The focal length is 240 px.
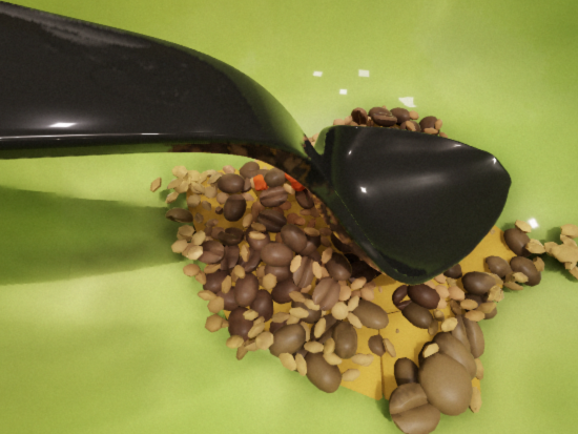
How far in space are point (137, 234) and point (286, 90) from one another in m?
0.08

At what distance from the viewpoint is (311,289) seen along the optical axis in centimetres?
8.4

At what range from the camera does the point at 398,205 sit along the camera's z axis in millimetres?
85

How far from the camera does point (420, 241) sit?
0.08 meters

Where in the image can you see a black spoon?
[438, 189]

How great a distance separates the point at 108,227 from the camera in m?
0.07

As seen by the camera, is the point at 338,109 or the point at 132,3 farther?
the point at 338,109

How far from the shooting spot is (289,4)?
0.09 meters

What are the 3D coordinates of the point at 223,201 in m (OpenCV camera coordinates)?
(-0.024, -0.006, 0.091)

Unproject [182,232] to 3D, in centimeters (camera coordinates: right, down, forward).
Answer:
(-3.3, 0.5, 7.9)

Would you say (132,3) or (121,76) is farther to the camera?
(132,3)

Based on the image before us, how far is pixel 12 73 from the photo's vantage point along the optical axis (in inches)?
0.83

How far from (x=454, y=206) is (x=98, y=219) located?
0.376ft

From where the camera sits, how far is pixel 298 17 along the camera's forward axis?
9.5 centimetres

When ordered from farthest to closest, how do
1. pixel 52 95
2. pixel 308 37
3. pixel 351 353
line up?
pixel 308 37, pixel 351 353, pixel 52 95

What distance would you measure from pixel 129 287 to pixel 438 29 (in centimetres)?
14.2

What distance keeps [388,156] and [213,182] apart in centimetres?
6.6

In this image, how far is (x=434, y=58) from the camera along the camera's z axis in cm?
9.6
